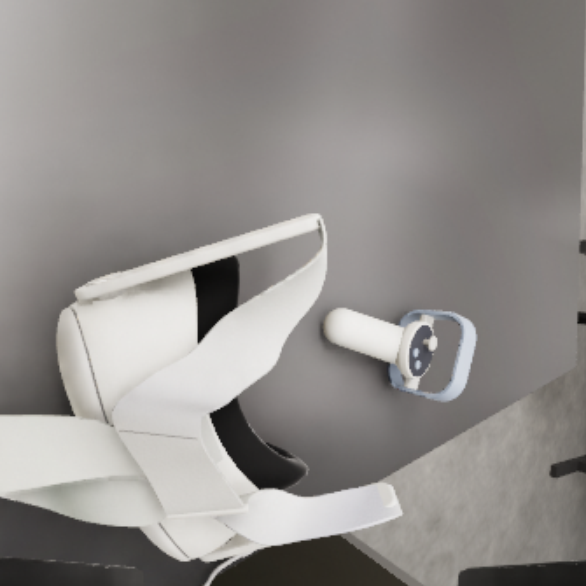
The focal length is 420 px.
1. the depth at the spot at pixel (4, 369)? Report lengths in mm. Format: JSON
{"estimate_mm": 246}
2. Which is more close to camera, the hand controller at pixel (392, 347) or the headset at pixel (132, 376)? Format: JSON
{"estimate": "headset"}
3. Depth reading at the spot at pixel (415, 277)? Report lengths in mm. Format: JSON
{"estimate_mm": 461}
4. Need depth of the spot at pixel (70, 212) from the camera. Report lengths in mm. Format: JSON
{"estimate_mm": 267}
